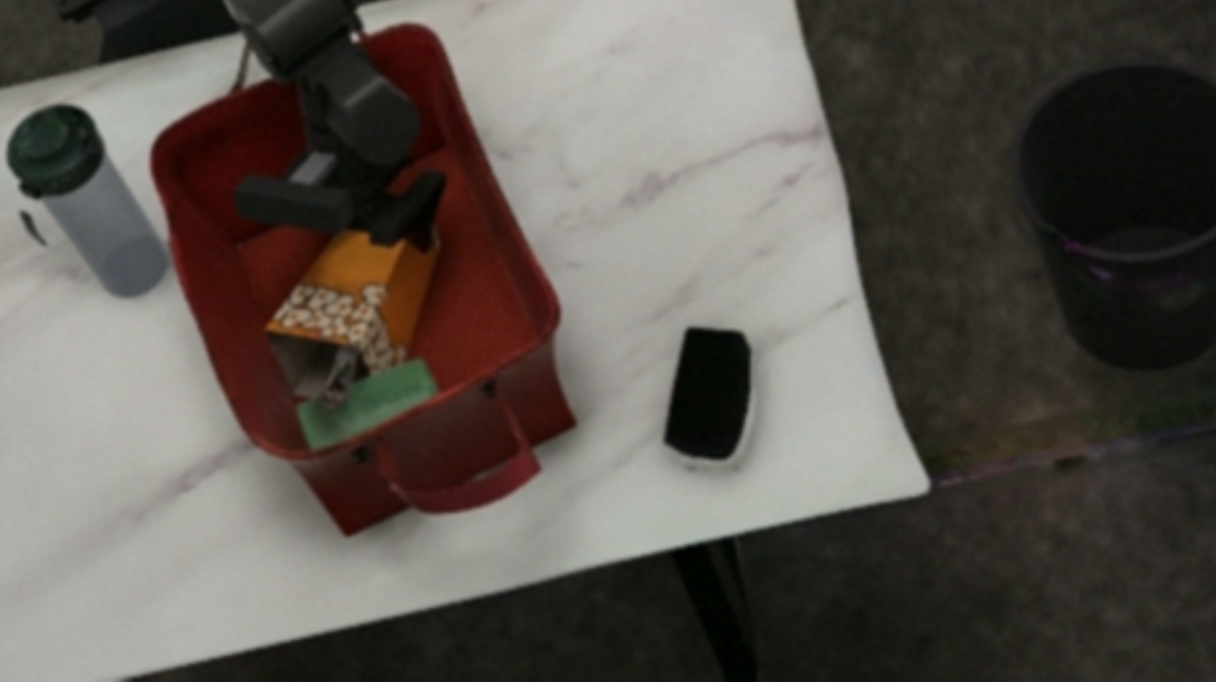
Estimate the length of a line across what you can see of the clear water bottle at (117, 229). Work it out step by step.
True size ~ 6.7 cm
Edge pixels: (79, 256), (143, 211)
Apparent size = sqrt((143 - 79)**2 + (256 - 211)**2) = 78 px
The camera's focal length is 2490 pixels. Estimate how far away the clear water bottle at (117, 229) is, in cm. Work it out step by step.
Depth = focal length * true size / apparent size = 2490 * 6.7 / 78 = 213.9 cm
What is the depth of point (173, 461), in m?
2.086
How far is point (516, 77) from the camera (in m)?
2.225
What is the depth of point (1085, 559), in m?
2.620
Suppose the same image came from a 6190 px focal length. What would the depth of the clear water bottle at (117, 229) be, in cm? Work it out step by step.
Depth = focal length * true size / apparent size = 6190 * 6.7 / 78 = 531.7 cm
